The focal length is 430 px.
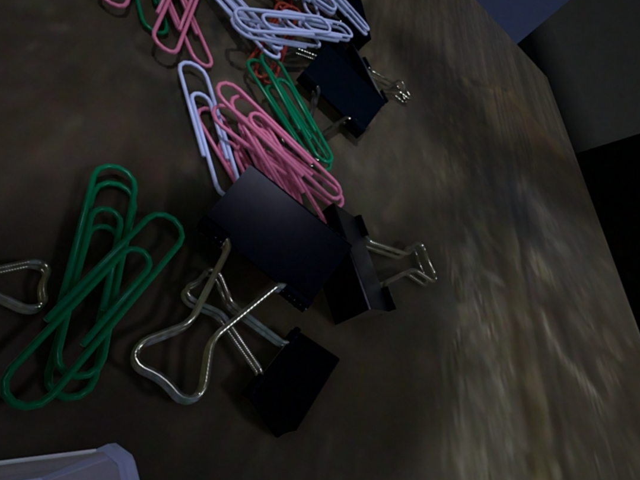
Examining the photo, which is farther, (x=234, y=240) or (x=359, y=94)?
(x=359, y=94)

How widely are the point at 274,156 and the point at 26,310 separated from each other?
0.075 metres

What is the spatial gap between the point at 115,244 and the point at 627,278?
78.4 centimetres

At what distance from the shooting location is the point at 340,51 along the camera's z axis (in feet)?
0.605

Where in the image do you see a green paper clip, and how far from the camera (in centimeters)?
(50,396), 6.9 centimeters

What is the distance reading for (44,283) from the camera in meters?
0.077

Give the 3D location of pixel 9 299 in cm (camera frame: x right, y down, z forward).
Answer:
(-5.3, 1.0, 7.2)

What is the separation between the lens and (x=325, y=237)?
106 mm

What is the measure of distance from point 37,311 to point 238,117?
2.73 inches

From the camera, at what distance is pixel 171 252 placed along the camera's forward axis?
94mm

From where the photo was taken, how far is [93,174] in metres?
0.092

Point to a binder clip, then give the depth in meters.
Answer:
(2, 298), 0.072 meters

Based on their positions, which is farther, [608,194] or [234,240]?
[608,194]

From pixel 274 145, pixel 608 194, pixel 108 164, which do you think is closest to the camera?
pixel 108 164

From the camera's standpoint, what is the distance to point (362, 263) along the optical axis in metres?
0.124

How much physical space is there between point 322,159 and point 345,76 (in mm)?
51

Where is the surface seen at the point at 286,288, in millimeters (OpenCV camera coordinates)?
(-8, 11, 99)

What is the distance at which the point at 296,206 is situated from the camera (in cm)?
10.5

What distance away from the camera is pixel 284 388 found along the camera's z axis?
9.5 cm
